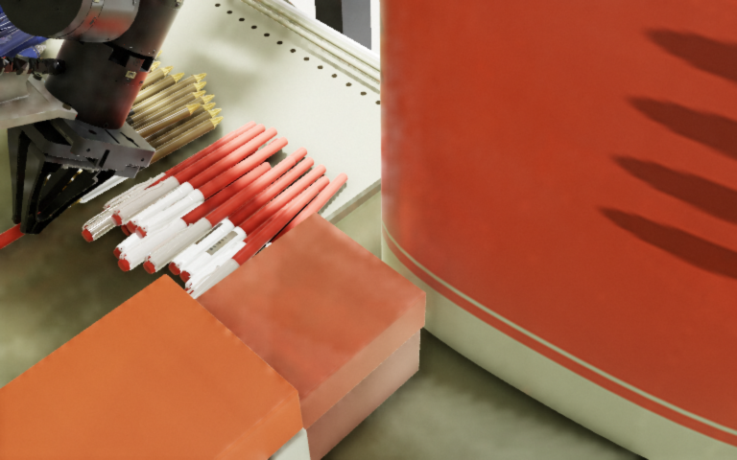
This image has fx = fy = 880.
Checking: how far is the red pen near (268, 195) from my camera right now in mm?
647 millimeters
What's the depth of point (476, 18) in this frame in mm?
282 millimeters
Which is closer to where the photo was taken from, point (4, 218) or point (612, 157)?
Point (612, 157)
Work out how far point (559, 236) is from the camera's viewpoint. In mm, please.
320 millimeters
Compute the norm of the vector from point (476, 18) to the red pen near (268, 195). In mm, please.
383 millimeters
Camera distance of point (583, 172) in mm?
293 millimeters
